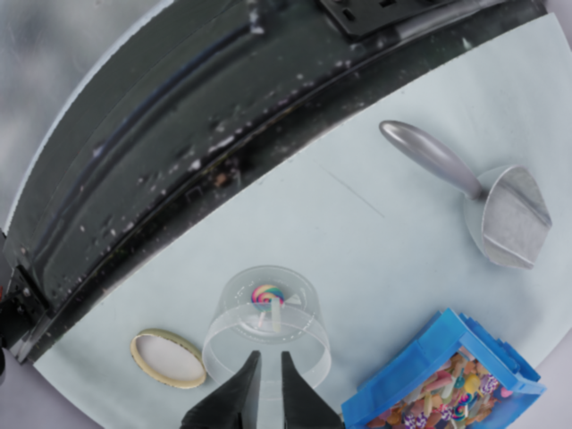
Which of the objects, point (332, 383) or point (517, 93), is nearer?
point (517, 93)

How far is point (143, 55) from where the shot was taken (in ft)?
0.437

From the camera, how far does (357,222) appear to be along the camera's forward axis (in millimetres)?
175

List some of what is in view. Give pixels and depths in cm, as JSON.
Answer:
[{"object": "silver metal scoop", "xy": [493, 222], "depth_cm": 16.8}]

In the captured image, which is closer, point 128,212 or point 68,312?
point 128,212

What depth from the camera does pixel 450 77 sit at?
0.475 ft

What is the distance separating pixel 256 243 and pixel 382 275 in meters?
0.105

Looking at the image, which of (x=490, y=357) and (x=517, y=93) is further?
(x=517, y=93)

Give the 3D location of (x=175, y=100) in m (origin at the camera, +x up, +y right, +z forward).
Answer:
(0.078, -0.076, 0.145)

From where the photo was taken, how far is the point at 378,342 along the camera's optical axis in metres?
0.210

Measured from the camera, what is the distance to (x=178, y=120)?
0.149 meters

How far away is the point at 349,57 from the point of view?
0.140 meters

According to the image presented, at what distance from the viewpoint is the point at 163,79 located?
0.140 m

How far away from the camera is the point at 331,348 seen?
20.9 cm

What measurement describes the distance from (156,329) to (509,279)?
0.390 metres

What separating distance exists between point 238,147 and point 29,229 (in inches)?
9.99

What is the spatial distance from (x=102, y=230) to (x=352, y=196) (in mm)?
204

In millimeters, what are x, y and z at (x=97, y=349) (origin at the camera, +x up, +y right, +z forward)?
(-171, -237, 215)
